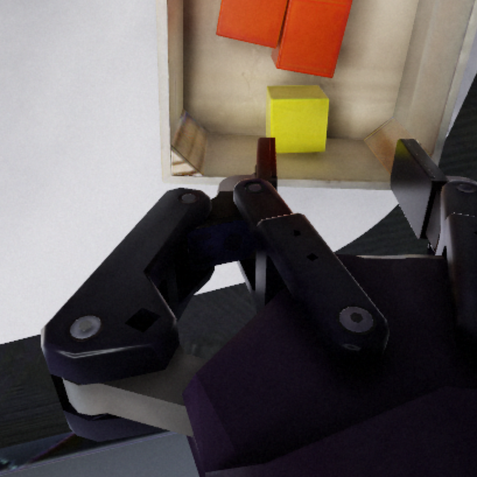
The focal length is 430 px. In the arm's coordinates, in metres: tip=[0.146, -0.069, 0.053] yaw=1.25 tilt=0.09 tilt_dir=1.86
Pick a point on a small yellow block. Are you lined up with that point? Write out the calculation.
Small yellow block: pixel (302, 117)
Where the gripper would land: (309, 114)
Gap right in the picture: about -0.004 m
Gap up in the picture: about -0.001 m
Picture right, in the arm's axes = (cos(yaw), sin(yaw)) = (cos(1.25), sin(1.25)) = (0.315, 0.949)
Picture up, in the arm's axes = (-sin(yaw), cos(yaw)) = (-0.949, 0.315)
Move = gap right * picture right + gap up * picture up = -0.004 * (0.315, 0.949) + (-0.001) * (-0.949, 0.315) = (0.000, -0.004) m
Goal = tip + move = (0.146, -0.069) + (0.000, -0.004) = (0.146, -0.073) m
Length of the move = sqrt(0.000^2 + (-0.004)^2) = 0.004 m
Lined up (within 0.02 m)? 0.004 < 0.02, so yes
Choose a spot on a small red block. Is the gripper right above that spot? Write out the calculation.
Small red block: pixel (262, 8)
Where the gripper would land: (309, 114)
Gap right in the picture: about -0.025 m
Gap up in the picture: about 0.050 m
Picture right, in the arm's axes = (cos(yaw), sin(yaw)) = (cos(1.25), sin(1.25)) = (0.315, 0.949)
Picture up, in the arm's axes = (-sin(yaw), cos(yaw)) = (-0.949, 0.315)
Move = gap right * picture right + gap up * picture up = -0.025 * (0.315, 0.949) + 0.050 * (-0.949, 0.315) = (-0.055, -0.008) m
Goal = tip + move = (0.146, -0.069) + (-0.055, -0.008) = (0.091, -0.077) m
Length of the move = sqrt((-0.055)^2 + (-0.008)^2) = 0.056 m
Lined up (within 0.02 m)? 0.056 >= 0.02, so no
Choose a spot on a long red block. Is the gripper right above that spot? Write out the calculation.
Long red block: pixel (309, 41)
Where the gripper would land: (309, 114)
Gap right in the picture: about -0.002 m
Gap up in the picture: about 0.036 m
Picture right, in the arm's axes = (cos(yaw), sin(yaw)) = (cos(1.25), sin(1.25)) = (0.315, 0.949)
Picture up, in the arm's axes = (-sin(yaw), cos(yaw)) = (-0.949, 0.315)
Move = gap right * picture right + gap up * picture up = -0.002 * (0.315, 0.949) + 0.036 * (-0.949, 0.315) = (-0.035, 0.009) m
Goal = tip + move = (0.146, -0.069) + (-0.035, 0.009) = (0.111, -0.060) m
Length of the move = sqrt((-0.035)^2 + 0.009^2) = 0.036 m
Lined up (within 0.02 m)? 0.036 >= 0.02, so no
